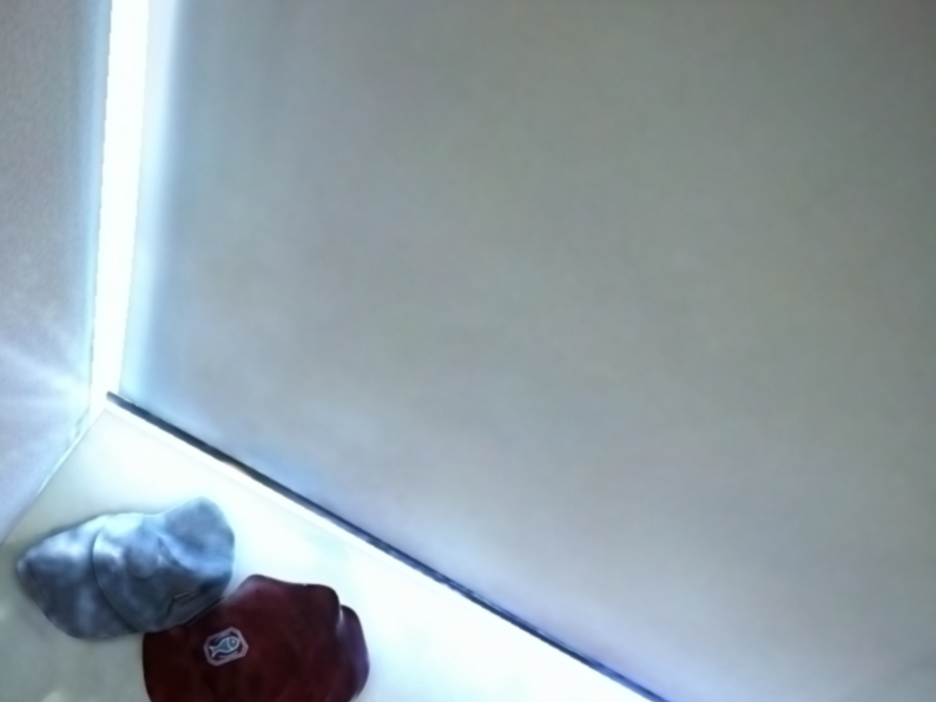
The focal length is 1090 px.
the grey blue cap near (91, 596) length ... 0.25 m.
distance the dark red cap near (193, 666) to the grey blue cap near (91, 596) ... 0.15 m.
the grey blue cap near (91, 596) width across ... 0.15 m.
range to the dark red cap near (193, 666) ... 1.31 m.
